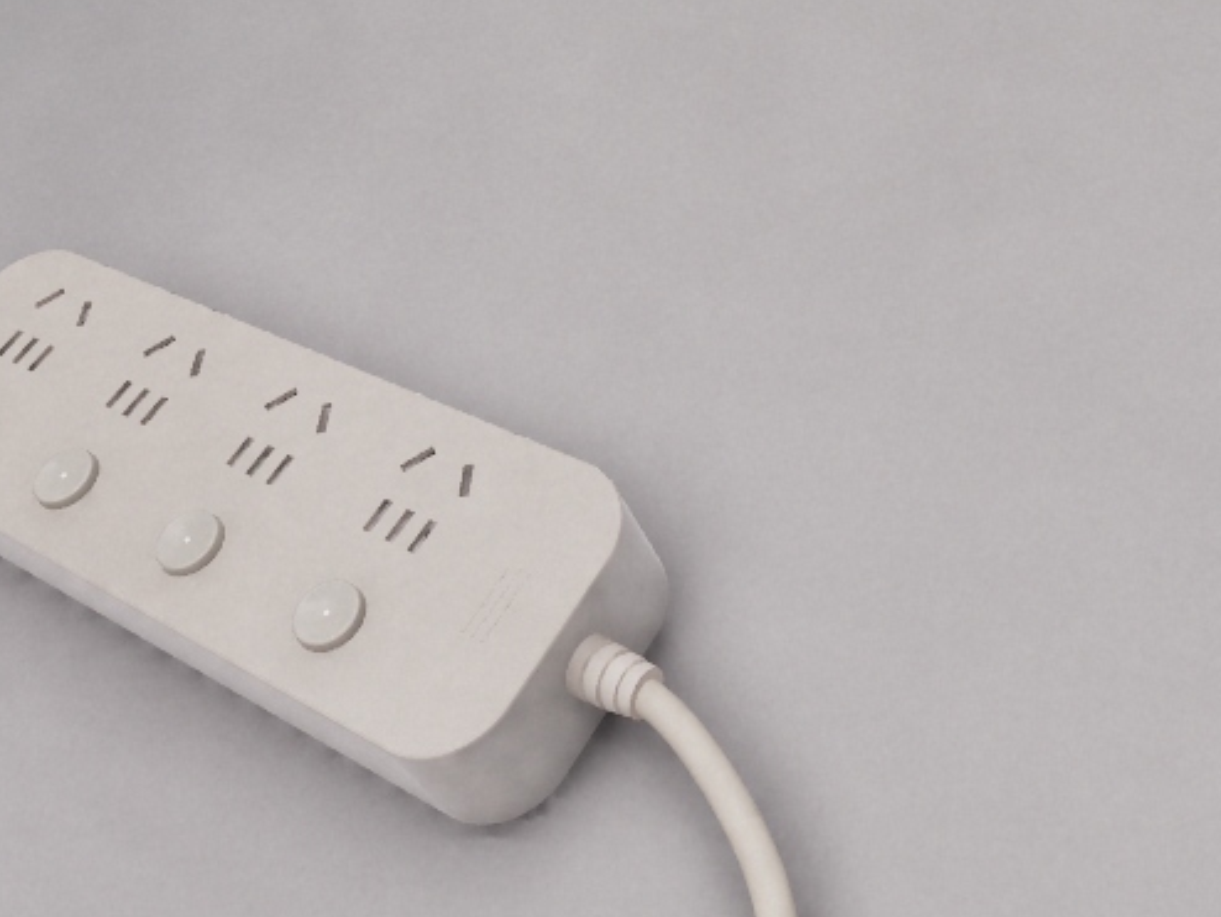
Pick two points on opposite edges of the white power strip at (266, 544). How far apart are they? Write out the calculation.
Real span ≈ 7.0 cm
Edge pixels: (195, 668), (366, 373)
Span in pixels = √((366 - 195)² + (668 - 373)²) = 341 px
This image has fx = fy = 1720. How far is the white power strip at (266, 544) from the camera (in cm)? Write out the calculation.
Distance from the camera = focal length × real span / span in pixels = 1720 × 7.0 / 341 = 35.3 cm
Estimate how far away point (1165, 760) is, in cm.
30.8
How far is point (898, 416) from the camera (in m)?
0.37
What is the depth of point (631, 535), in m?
0.34
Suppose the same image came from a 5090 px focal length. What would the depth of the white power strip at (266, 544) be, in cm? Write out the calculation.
Distance from the camera = focal length × real span / span in pixels = 5090 × 7.0 / 341 = 104.5 cm
